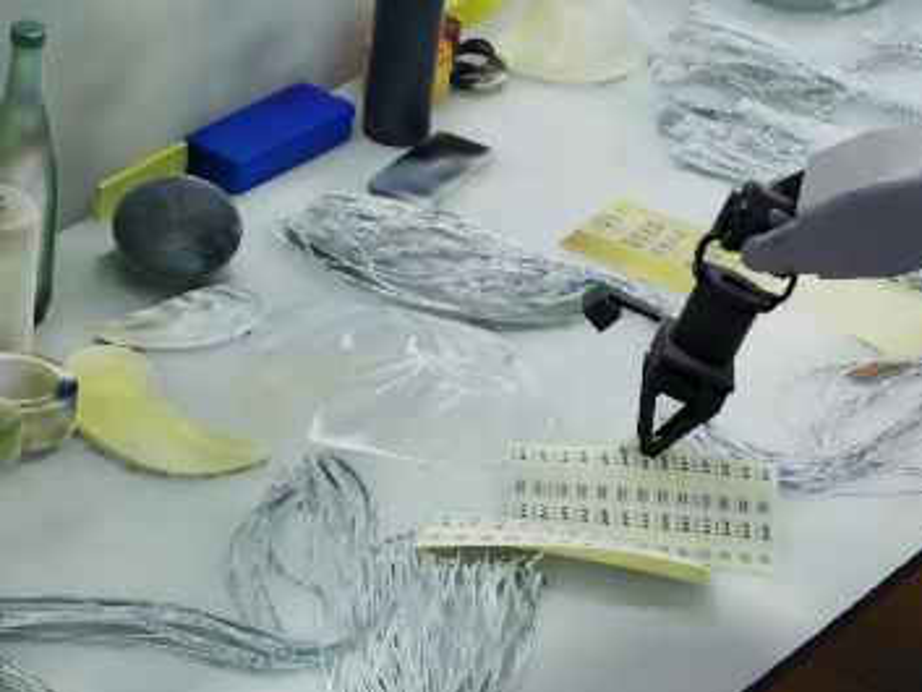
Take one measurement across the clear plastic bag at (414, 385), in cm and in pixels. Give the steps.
Physical size ≈ 27.5 cm
Endpoints: (237, 363), (555, 403)
Apparent size = √((555 - 237)² + (403 - 363)²) = 321 px
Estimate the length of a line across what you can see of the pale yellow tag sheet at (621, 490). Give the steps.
Physical size ≈ 22.7 cm
Endpoints: (509, 469), (778, 521)
Apparent size = √((778 - 509)² + (521 - 469)²) = 274 px
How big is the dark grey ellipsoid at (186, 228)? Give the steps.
Physical size ≈ 11.3 cm
Endpoints: (112, 228), (242, 228)
Apparent size = 242 - 112 = 130 px
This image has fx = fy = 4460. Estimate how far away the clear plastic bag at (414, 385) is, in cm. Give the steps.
Distance from the camera = focal length · physical size / apparent size = 4460 · 27.5 / 321 = 382.1 cm
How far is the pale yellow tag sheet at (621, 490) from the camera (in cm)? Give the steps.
Distance from the camera = focal length · physical size / apparent size = 4460 · 22.7 / 274 = 369.5 cm
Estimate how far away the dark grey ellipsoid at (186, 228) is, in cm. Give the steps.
Distance from the camera = focal length · physical size / apparent size = 4460 · 11.3 / 130 = 387.7 cm
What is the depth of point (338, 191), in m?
4.07
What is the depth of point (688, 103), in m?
4.33
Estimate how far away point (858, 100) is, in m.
4.44
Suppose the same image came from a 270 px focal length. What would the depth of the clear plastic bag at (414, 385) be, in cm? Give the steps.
Distance from the camera = focal length · physical size / apparent size = 270 · 27.5 / 321 = 23.1 cm
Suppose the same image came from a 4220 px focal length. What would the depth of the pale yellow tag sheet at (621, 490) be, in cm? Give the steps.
Distance from the camera = focal length · physical size / apparent size = 4220 · 22.7 / 274 = 349.6 cm
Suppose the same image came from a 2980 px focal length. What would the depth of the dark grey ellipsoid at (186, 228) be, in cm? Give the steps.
Distance from the camera = focal length · physical size / apparent size = 2980 · 11.3 / 130 = 259.0 cm
